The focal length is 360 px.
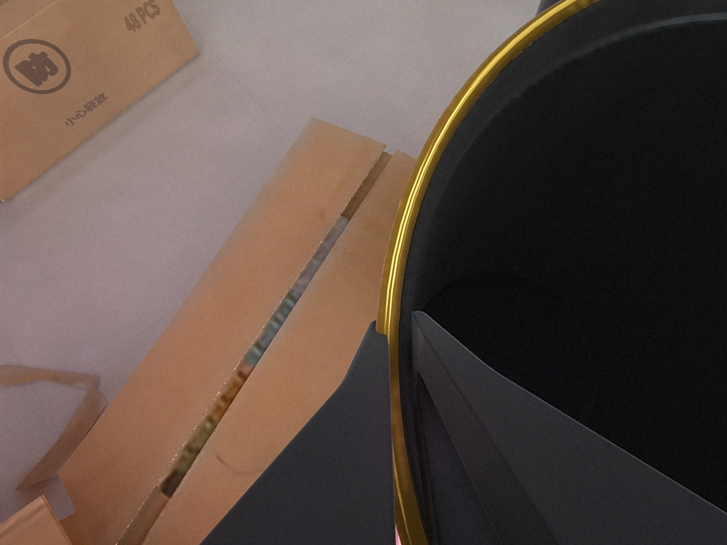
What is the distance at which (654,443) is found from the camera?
0.254 m

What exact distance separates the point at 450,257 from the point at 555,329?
0.538ft

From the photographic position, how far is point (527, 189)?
0.210 meters

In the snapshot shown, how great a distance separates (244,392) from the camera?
23.39 inches

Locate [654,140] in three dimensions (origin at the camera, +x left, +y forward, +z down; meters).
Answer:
(-0.142, 0.176, -0.064)

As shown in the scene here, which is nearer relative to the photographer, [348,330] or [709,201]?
[709,201]

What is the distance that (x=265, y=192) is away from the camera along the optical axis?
0.718 m

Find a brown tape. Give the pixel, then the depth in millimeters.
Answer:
(82, 423), 764 millimeters

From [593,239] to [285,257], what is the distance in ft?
1.650

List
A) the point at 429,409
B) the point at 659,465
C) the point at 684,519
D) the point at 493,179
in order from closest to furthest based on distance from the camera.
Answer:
1. the point at 684,519
2. the point at 429,409
3. the point at 493,179
4. the point at 659,465

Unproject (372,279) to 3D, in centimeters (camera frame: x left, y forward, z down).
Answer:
(-1.6, 65.1, 1.2)

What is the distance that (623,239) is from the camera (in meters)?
0.248

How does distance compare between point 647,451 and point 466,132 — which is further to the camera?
point 647,451

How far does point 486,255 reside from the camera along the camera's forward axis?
0.307 meters

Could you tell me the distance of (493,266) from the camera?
33.7cm

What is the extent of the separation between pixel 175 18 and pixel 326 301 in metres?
0.827

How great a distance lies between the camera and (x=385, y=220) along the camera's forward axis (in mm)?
670

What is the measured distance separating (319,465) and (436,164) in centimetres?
7.6
